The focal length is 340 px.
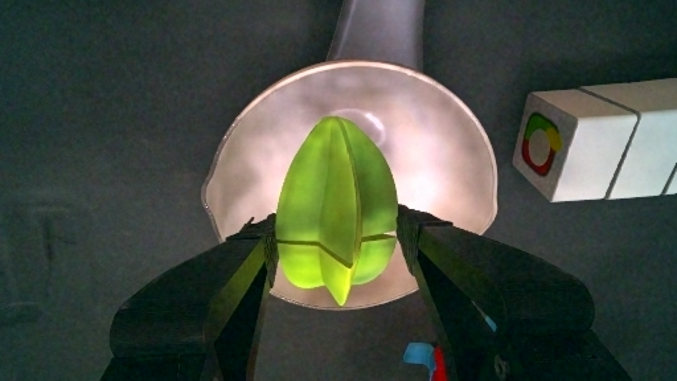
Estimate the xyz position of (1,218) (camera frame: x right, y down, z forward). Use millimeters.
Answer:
(-179, 15, 182)

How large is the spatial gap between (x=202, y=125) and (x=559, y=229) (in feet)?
0.660

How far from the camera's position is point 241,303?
0.115 m

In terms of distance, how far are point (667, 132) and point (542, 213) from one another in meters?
0.074

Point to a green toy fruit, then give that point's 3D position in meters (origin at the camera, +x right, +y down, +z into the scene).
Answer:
(355, 196), at (0.006, 0.002, 0.115)

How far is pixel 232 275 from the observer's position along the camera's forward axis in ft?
0.284

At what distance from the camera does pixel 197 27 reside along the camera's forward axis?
0.448 feet

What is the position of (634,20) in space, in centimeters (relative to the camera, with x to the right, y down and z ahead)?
(12.1, -6.9, 14.0)

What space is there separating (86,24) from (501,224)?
218 millimetres

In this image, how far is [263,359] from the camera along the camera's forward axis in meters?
0.255

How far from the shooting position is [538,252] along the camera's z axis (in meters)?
0.206

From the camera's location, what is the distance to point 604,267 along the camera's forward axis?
21.4 centimetres

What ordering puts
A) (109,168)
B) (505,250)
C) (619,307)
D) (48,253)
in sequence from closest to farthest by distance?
(505,250) < (109,168) < (48,253) < (619,307)

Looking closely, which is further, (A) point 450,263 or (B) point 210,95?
(B) point 210,95

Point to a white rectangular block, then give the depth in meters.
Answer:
(570,144), 0.127 meters

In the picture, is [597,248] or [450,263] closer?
[450,263]

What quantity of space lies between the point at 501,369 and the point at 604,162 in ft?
0.335

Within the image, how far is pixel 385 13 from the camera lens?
0.360ft

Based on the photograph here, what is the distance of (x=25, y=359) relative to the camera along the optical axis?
24.7cm
